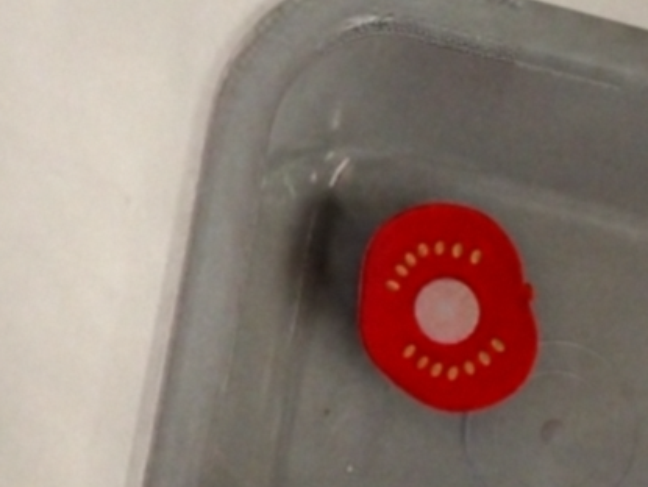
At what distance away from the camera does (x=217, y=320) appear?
0.147 m

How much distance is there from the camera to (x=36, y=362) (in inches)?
5.61

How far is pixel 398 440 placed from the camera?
8.74 inches

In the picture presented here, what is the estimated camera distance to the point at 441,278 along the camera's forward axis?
0.205 meters

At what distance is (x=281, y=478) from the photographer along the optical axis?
0.695 feet

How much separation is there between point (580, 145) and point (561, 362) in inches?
2.69

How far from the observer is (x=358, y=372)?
0.730 ft

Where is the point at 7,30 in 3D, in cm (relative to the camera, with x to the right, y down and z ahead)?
(-6.3, -4.1, 15.2)

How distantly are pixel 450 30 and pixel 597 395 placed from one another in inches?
5.11

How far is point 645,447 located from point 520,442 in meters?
0.042

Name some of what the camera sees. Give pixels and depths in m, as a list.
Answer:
- red tomato [411,305]: 0.202 m

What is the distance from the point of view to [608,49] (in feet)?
0.577

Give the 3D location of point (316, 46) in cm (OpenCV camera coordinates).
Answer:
(-0.2, -3.8, 16.2)

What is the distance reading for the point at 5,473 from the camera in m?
0.138
